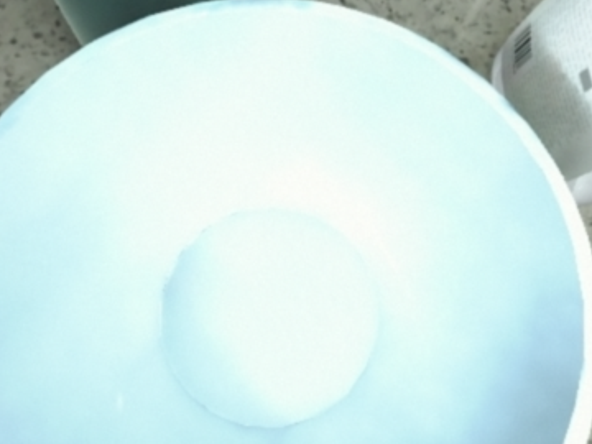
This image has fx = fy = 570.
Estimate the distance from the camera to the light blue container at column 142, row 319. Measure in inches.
8.8 inches
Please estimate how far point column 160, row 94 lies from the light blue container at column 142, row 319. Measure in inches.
3.4 inches
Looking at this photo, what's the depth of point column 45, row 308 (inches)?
7.7 inches
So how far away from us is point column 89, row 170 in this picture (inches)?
8.2 inches
